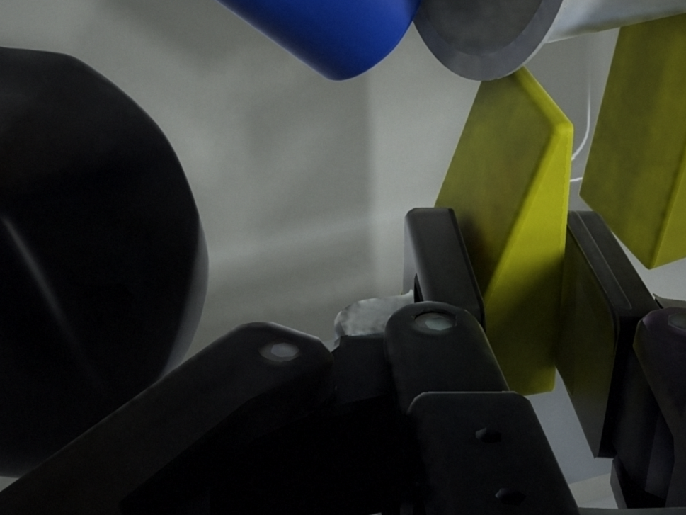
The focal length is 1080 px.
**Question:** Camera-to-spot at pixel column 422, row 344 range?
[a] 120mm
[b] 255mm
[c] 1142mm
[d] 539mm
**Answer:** a

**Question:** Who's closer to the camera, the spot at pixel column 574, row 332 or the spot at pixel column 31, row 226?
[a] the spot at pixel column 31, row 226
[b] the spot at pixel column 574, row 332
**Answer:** a

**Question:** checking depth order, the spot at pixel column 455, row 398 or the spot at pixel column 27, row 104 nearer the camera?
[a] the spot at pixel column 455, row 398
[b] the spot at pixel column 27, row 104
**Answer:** a

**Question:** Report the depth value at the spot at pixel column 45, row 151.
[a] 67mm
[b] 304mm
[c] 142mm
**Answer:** c

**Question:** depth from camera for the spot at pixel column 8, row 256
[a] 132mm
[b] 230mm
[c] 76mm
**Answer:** a

